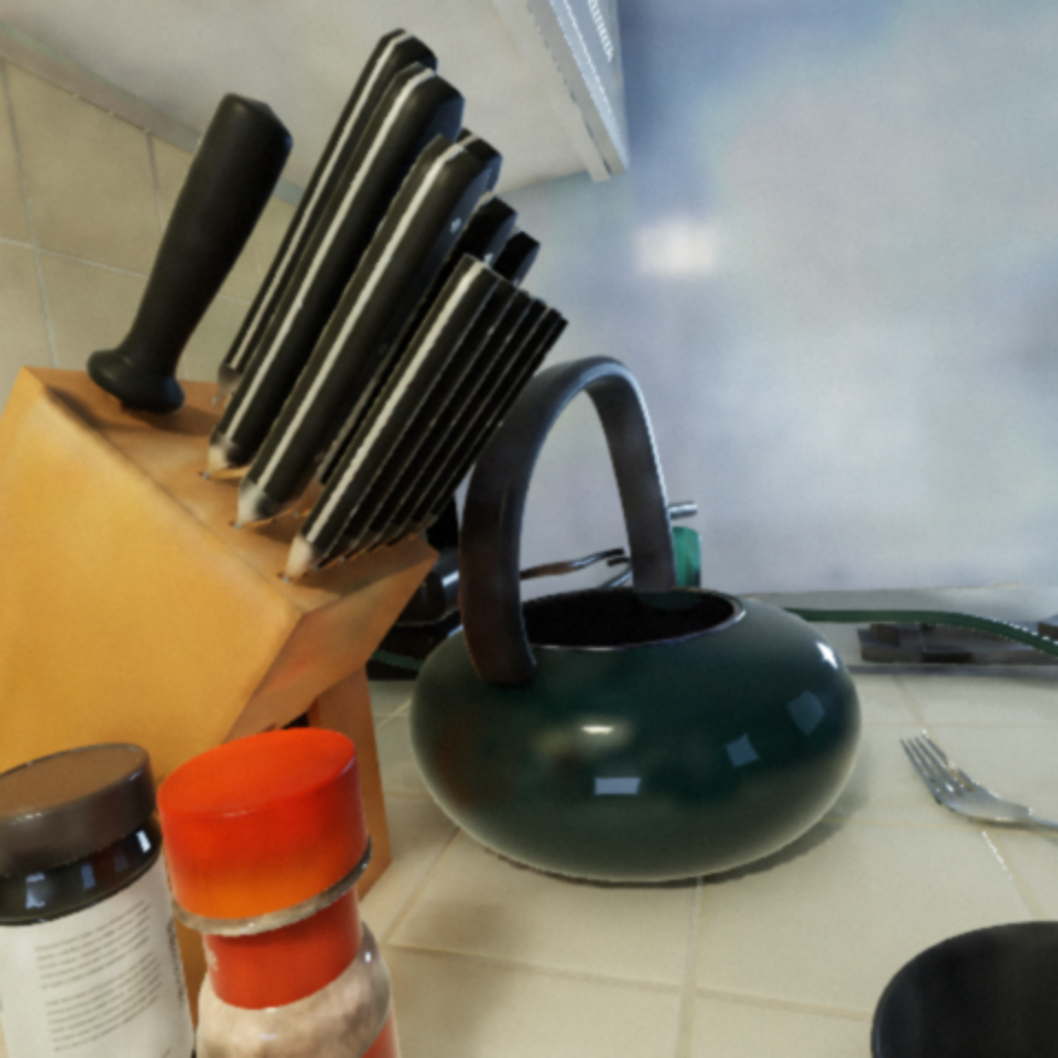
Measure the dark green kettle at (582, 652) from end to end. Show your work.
True span: about 17.4 cm
Opposite edges: (465, 494), (739, 865)
Span in pixels = sqrt((739 - 465)^2 + (865 - 494)^2) = 461 px
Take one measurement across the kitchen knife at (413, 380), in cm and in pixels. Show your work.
True span: about 10.3 cm
Opposite edges: (293, 581), (484, 262)
Span in pixels = sqrt((484 - 293)^2 + (581 - 262)^2) = 372 px
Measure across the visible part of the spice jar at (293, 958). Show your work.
True span: about 3.7 cm
Opposite edges: (207, 971), (376, 947)
Span in pixels = sqrt((376 - 207)^2 + (971 - 947)^2) = 171 px
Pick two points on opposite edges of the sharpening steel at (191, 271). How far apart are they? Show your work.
True span: about 10.0 cm
Opposite edges: (123, 405), (273, 112)
Span in pixels = sqrt((273 - 123)^2 + (405 - 112)^2) = 329 px
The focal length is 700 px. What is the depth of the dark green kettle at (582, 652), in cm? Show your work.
Distance = focal length * true span / span in pixels = 700 * 17.4 / 461 = 26.4 cm
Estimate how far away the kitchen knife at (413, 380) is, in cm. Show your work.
Distance = focal length * true span / span in pixels = 700 * 10.3 / 372 = 19.4 cm
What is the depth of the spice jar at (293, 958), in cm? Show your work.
Distance = focal length * true span / span in pixels = 700 * 3.7 / 171 = 15.1 cm
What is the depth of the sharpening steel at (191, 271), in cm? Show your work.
Distance = focal length * true span / span in pixels = 700 * 10.0 / 329 = 21.3 cm
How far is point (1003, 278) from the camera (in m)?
0.631
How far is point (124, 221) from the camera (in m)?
0.488
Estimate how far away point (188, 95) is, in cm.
51.4
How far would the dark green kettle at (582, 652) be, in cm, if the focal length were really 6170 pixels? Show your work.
Distance = focal length * true span / span in pixels = 6170 * 17.4 / 461 = 232.9 cm
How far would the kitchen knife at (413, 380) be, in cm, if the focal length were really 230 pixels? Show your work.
Distance = focal length * true span / span in pixels = 230 * 10.3 / 372 = 6.4 cm
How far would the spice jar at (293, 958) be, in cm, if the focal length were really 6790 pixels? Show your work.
Distance = focal length * true span / span in pixels = 6790 * 3.7 / 171 = 146.9 cm
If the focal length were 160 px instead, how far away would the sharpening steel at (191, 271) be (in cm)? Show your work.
Distance = focal length * true span / span in pixels = 160 * 10.0 / 329 = 4.9 cm
